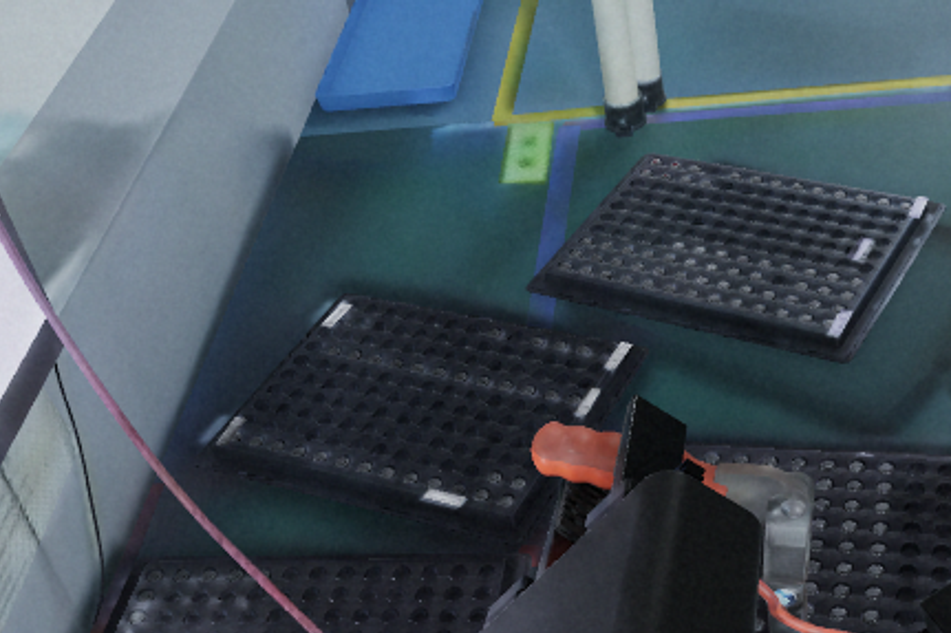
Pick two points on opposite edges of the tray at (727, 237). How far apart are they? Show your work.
Physical size: about 27.3 cm
Edge pixels: (591, 213), (899, 284)
Size in the image = sqrt((899 - 591)^2 + (284 - 213)^2) = 316 px
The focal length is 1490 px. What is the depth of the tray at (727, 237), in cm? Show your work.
Distance from the camera = focal length * physical size / size in the image = 1490 * 27.3 / 316 = 128.7 cm
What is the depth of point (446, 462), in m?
1.063
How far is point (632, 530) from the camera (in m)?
0.439
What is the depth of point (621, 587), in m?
0.421
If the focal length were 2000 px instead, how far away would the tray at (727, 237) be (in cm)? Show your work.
Distance from the camera = focal length * physical size / size in the image = 2000 * 27.3 / 316 = 172.8 cm
